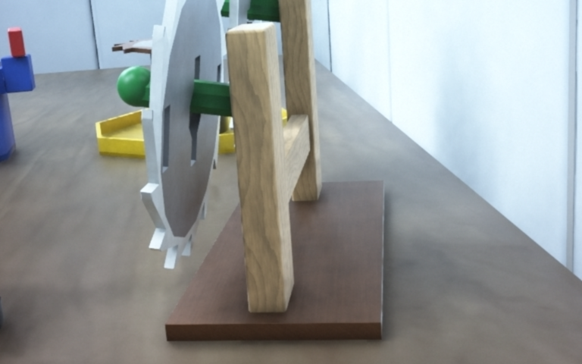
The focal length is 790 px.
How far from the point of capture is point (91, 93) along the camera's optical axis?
3.473ft

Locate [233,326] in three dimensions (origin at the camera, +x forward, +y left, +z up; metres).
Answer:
(0.327, 0.024, -0.060)

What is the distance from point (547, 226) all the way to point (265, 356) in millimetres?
188

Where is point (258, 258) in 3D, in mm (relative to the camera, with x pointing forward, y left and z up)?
(328, 14, -32)

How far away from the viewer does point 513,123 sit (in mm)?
458

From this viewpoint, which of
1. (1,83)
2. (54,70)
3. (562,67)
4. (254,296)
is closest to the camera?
(254,296)

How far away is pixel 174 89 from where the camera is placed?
11.47 inches

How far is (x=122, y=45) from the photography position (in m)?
0.713

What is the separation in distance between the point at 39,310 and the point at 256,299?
0.113 m

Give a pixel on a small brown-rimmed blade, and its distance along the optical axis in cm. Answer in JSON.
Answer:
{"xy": [141, 47], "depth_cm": 68.0}

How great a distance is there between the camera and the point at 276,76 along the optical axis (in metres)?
0.327

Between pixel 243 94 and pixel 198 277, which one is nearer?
pixel 243 94

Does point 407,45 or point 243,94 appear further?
point 407,45

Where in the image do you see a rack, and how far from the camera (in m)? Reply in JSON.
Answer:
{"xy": [289, 287], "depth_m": 0.348}

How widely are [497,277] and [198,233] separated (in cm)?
17.8

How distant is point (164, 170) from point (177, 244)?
0.148ft

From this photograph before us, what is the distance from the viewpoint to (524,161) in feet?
1.467

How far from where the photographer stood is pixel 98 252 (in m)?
0.447

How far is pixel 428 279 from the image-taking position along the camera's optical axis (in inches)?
14.90
